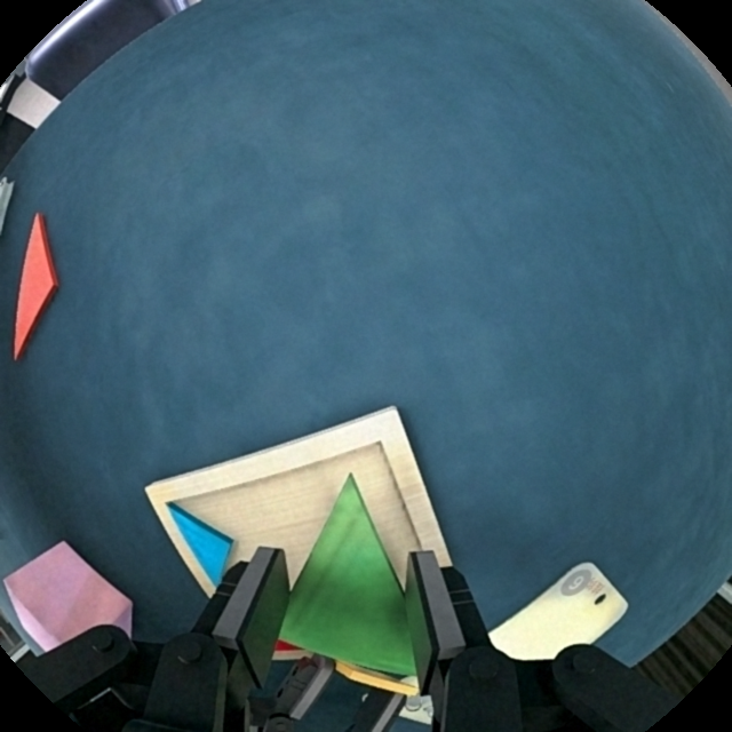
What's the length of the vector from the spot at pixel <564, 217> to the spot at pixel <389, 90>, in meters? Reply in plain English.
The distance from the spot at pixel <564, 217> to the spot at pixel <389, 90> is 0.098 meters.
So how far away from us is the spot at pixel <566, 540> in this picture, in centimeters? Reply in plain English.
In this image, the depth of the spot at pixel <566, 540> is roughly 11.6 centimeters.
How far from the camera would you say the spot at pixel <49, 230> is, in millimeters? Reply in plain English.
Measured from the camera, the spot at pixel <49, 230> is 117 millimeters away.
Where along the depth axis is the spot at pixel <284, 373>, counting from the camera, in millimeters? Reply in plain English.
The distance from the camera to the spot at pixel <284, 373> is 116 millimeters.
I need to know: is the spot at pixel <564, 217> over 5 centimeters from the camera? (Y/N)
Y.
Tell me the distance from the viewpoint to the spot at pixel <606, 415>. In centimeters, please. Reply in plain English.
Along the camera's viewing axis, the spot at pixel <606, 415> is 11.3 centimeters out.
